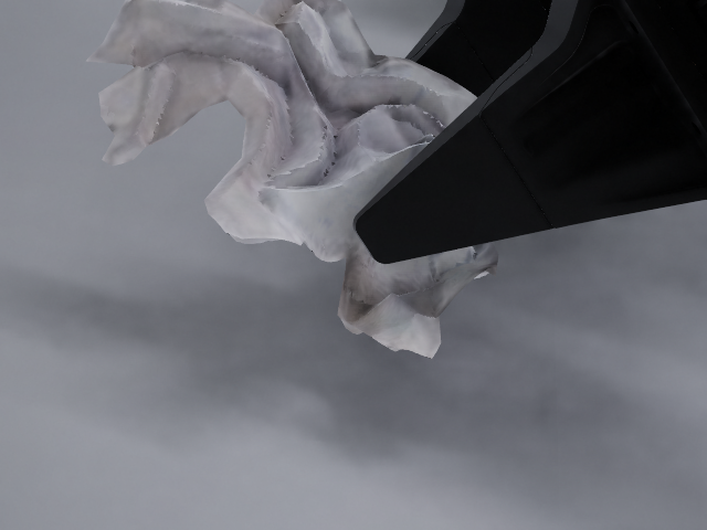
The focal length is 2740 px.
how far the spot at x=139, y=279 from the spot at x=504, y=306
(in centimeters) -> That's roughly 8.4 cm.
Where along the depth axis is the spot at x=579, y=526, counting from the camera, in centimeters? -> Approximately 54.8 cm.
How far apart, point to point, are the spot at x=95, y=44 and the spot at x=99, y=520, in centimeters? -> 22.8 cm or so.
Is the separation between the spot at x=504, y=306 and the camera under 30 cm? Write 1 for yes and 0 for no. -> 0
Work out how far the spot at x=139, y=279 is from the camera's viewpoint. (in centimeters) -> I'd estimate 63.1 cm.
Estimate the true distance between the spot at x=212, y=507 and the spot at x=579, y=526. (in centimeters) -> Close to 7.4 cm.
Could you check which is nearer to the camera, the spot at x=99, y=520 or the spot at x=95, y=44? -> Should be the spot at x=99, y=520.
